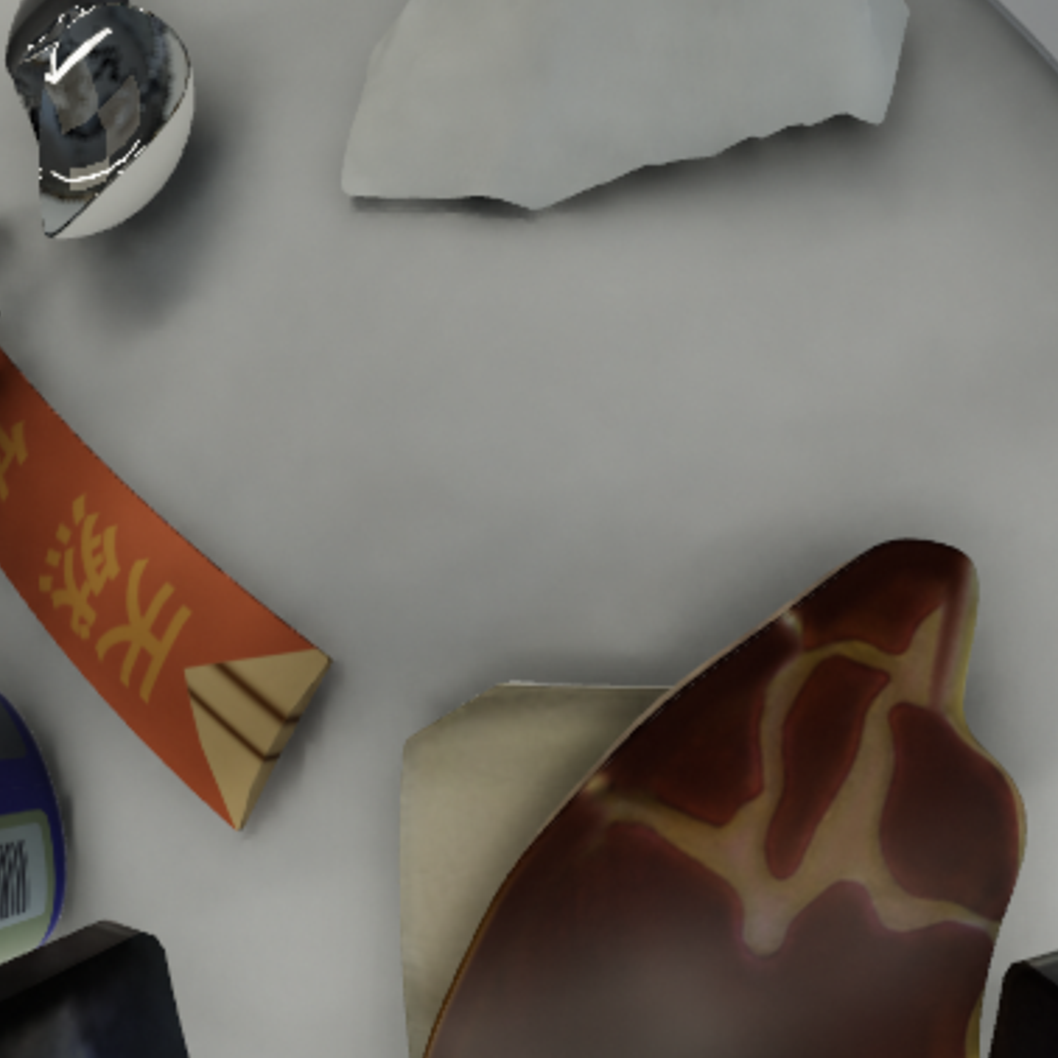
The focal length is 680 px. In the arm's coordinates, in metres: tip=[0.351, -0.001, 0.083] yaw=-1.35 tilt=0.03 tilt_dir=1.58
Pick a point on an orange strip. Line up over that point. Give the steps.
Orange strip: pixel (113, 569)
Where the gripper would land: (583, 992)
Error right in the picture ~ -0.069 m
Error up in the picture ~ 0.048 m
Picture right, in the arm's axes = (cos(yaw), sin(yaw)) = (cos(-1.35), sin(-1.35)) = (0.219, -0.976)
Picture up, in the arm's axes = (-sin(yaw), cos(yaw)) = (0.976, 0.219)
Move = error right * picture right + error up * picture up = -0.069 * (0.219, -0.976) + 0.048 * (0.976, 0.219) = (0.032, 0.078) m
Goal = tip + move = (0.351, -0.001) + (0.032, 0.078) = (0.383, 0.077) m
Distance to move = sqrt(0.032**2 + 0.078**2) = 0.084 m
Lined up before the move (within 0.02 m)? 0.084 >= 0.02, so no
